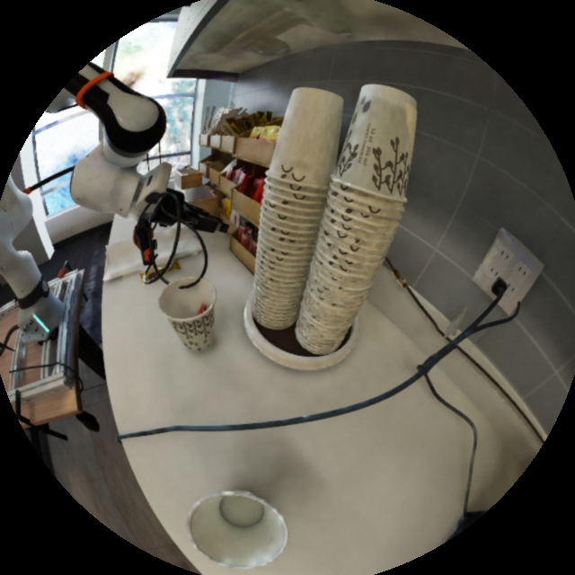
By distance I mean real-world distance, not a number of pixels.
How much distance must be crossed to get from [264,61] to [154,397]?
1.055m

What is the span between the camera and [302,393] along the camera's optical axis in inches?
12.08

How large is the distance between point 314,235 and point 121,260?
0.554m

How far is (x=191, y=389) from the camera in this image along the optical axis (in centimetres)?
27.7

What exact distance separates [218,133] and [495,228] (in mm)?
857

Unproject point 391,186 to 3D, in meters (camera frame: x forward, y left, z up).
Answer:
(0.160, -0.097, 0.094)

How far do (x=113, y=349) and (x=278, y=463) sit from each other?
13.72 inches

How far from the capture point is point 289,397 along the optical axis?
298mm

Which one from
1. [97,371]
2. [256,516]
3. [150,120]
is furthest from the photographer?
[97,371]

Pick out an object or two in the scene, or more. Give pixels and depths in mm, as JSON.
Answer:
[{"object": "paper cup", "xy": [241, 513], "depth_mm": 144}, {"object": "white round tray", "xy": [276, 340], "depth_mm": 348}]

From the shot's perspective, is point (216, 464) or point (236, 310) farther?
point (236, 310)

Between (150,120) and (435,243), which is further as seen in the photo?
(435,243)

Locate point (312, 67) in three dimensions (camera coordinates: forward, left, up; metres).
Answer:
(0.350, -0.071, 0.633)

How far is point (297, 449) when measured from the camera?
0.235m

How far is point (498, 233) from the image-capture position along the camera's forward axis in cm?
21.4

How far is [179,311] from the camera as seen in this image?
12.49 inches

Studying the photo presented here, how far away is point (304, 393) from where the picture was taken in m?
0.307

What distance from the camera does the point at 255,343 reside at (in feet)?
1.134
